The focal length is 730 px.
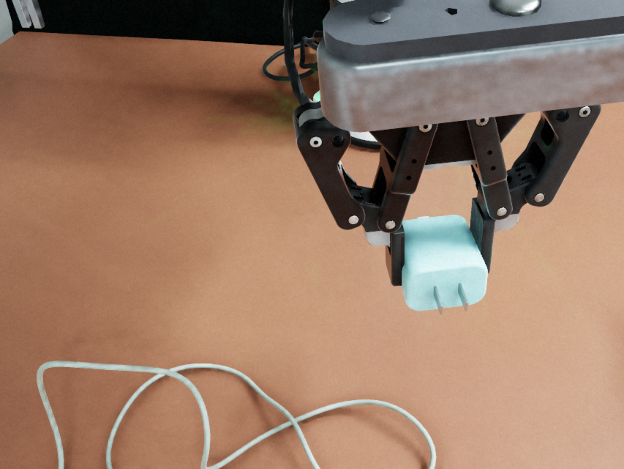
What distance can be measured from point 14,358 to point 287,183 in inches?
12.10

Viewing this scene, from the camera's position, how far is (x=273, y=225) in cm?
69.6

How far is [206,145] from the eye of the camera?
82.8cm

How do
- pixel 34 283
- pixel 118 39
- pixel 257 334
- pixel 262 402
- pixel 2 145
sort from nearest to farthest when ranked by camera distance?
pixel 262 402 → pixel 257 334 → pixel 34 283 → pixel 2 145 → pixel 118 39

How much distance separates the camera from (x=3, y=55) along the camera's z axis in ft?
3.631

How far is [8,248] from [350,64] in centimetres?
58.9

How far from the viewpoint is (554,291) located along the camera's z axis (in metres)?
0.583

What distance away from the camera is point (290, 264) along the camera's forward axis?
0.647m

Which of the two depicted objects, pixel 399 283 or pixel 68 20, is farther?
pixel 68 20

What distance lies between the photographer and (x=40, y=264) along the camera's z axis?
0.689 m

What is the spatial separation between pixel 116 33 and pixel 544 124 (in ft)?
2.974

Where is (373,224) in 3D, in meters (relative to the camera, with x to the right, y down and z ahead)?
(0.030, -0.005, 0.356)

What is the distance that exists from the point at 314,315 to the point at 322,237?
10.2 centimetres

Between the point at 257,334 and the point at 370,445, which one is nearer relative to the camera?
the point at 370,445

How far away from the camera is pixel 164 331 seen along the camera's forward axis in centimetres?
59.9

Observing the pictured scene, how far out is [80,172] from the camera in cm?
81.2

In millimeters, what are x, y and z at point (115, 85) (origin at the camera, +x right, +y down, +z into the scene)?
(-264, -200, 980)
